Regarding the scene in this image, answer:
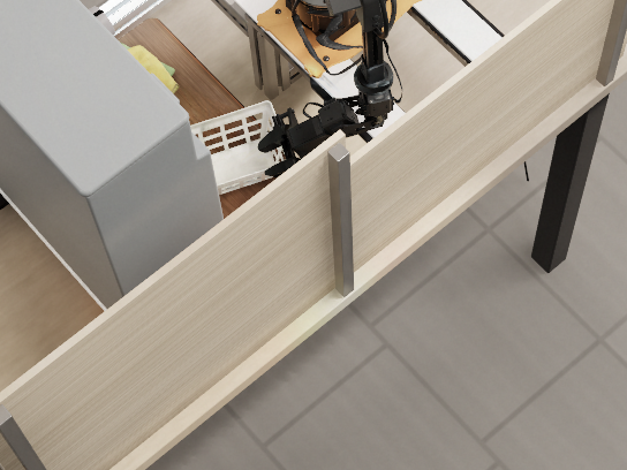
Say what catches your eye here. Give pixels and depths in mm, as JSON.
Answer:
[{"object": "washing machine", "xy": [43, 85], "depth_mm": 1693}]

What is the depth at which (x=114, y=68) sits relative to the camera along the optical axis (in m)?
1.699

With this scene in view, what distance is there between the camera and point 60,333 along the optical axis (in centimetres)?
223.1

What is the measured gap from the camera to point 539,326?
2998 mm

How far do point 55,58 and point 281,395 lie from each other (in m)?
1.360

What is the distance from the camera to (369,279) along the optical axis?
225.0 centimetres

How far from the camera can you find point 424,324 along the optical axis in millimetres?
3008

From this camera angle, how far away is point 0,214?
7.590 feet

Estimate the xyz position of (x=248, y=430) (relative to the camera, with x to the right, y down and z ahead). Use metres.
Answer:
(-0.120, 0.360, 2.932)

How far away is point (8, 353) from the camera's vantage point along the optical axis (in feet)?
7.288

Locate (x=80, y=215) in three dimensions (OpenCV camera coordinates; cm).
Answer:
(-25.6, -2.1, 174.9)

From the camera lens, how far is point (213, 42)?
2.426m
